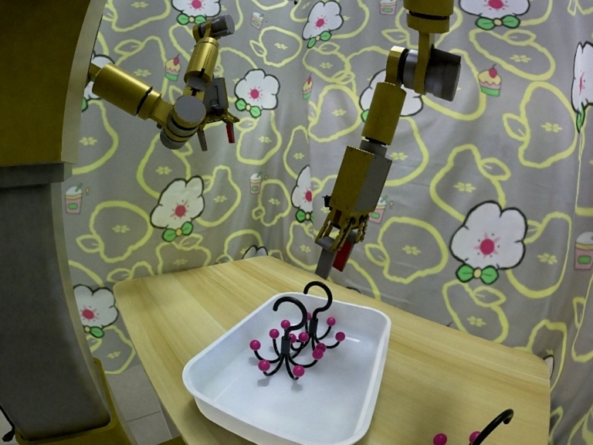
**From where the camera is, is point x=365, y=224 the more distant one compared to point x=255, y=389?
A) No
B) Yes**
B

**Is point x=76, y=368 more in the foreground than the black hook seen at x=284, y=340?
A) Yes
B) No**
A

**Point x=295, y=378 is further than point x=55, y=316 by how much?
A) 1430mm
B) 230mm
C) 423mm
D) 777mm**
B

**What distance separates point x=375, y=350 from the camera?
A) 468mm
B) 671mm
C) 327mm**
A

